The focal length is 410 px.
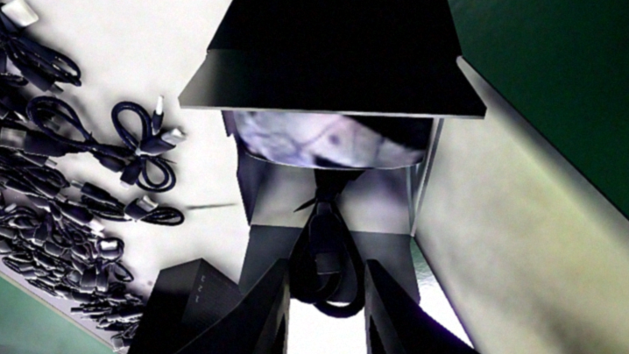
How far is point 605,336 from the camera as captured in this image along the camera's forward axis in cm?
6.6

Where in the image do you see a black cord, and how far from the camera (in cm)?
(326, 224), 12.6 cm

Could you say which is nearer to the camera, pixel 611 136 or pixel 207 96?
pixel 207 96

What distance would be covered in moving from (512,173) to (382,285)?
3.6 cm

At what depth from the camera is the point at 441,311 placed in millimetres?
417

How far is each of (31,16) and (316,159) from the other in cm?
18.8

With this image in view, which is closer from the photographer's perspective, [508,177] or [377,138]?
[508,177]

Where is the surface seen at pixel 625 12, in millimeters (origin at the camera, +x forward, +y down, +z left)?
(194, -76, -143)

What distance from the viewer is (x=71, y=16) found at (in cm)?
21.4

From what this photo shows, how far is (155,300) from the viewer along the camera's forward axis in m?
0.371

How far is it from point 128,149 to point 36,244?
0.515 feet

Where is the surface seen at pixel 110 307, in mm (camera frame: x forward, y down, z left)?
(456, 145, 228)

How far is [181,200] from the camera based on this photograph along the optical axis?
31.7 centimetres

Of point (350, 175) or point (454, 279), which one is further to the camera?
point (350, 175)

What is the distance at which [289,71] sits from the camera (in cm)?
8.3

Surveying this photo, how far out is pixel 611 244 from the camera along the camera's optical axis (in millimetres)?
61

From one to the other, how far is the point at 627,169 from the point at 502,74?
0.115 m

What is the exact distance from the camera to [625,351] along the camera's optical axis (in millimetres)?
63
